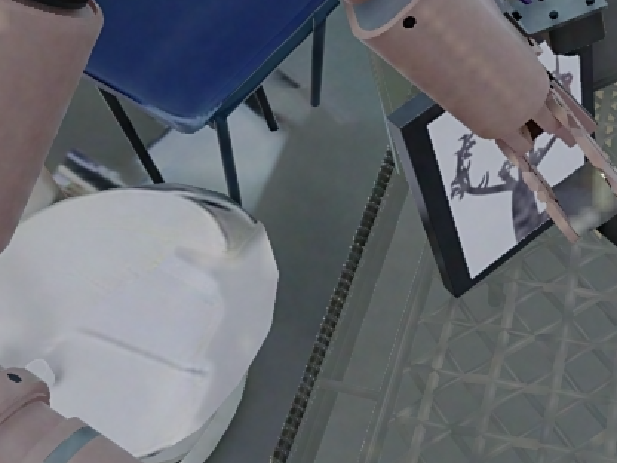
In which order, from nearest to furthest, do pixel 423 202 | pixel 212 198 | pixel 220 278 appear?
pixel 423 202, pixel 220 278, pixel 212 198

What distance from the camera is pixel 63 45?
0.267 metres

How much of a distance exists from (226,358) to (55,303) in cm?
27.8

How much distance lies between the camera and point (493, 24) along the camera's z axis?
1.130 ft

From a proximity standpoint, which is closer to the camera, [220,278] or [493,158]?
[493,158]

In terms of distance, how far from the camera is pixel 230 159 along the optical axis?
120.0 centimetres

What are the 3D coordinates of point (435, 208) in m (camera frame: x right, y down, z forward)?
(0.083, -0.015, 0.577)

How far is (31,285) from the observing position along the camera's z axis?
1.287 m

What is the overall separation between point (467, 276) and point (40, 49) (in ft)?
1.456

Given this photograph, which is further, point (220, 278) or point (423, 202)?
point (220, 278)

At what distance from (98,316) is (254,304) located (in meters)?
0.220

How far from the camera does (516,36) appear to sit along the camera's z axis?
367 mm

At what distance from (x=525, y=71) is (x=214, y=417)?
43.08 inches

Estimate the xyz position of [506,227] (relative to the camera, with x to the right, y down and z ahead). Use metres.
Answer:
(0.144, -0.003, 0.640)

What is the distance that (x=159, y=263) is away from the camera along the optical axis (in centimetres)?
123.4

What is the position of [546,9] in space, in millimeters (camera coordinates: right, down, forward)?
(104, -96, 381)

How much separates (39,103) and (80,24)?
0.090 feet

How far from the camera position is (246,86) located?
1.160 m

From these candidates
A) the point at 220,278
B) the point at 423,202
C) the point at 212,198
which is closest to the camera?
the point at 423,202

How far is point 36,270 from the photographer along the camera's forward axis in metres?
1.312

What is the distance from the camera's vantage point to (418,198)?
57.1 cm

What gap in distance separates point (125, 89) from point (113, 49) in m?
0.101
